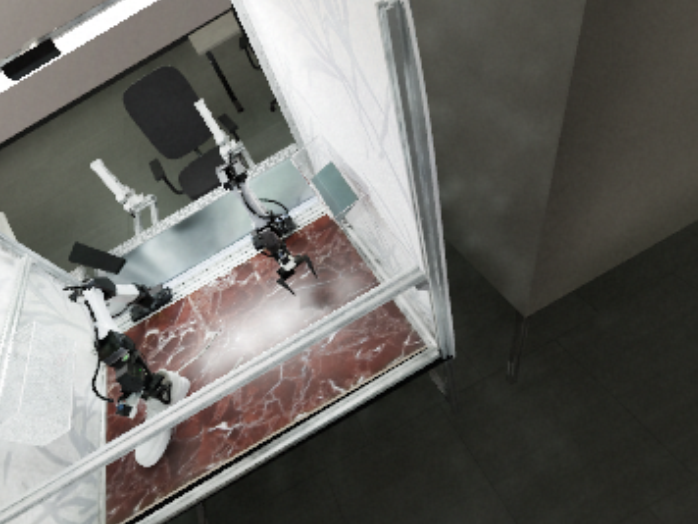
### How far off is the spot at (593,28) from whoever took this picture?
Roughly 0.53 m from the viewpoint.

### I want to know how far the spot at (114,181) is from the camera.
1.73 m from the camera.

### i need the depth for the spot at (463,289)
Looks like 2.05 m.

